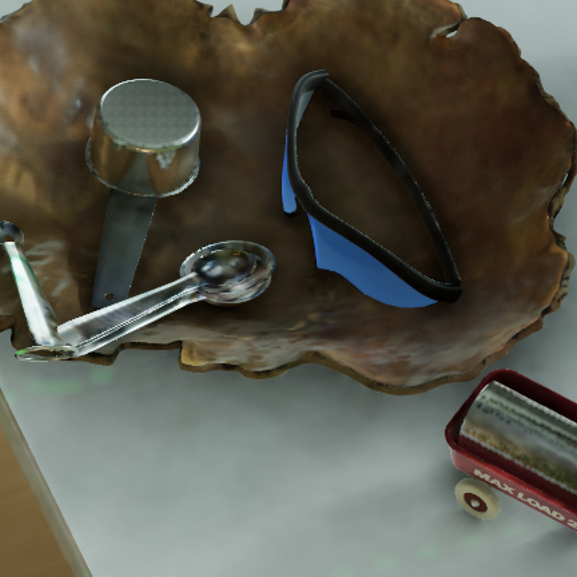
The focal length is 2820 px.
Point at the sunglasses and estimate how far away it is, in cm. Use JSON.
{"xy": [351, 247], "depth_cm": 124.5}
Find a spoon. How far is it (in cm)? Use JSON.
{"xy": [230, 281], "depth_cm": 126.0}
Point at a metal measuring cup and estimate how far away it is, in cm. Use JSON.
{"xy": [123, 155], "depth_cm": 126.5}
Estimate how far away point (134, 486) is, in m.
1.222
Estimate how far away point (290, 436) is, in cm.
123.6
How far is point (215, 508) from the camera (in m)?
1.215
